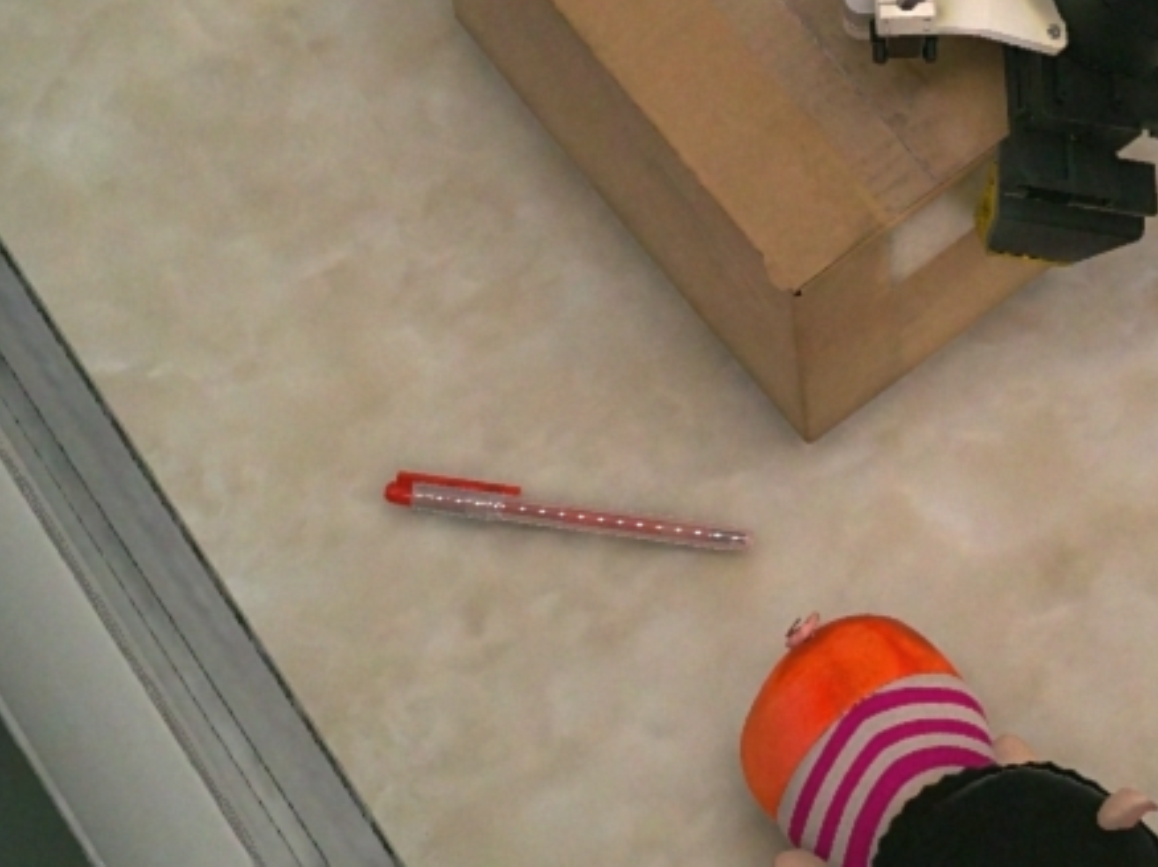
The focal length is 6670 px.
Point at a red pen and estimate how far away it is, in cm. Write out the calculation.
Position in the image: (522, 514)
Edges: (499, 506), (753, 540)
Size in pixels = √((753 − 499)² + (540 − 506)²) = 256 px
Actual size ≈ 9.8 cm
Depth = focal length × actual size / size in pixels = 6670 × 9.8 / 256 = 255.3 cm
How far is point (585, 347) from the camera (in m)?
2.571
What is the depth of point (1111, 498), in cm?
254.6
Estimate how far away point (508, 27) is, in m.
2.539
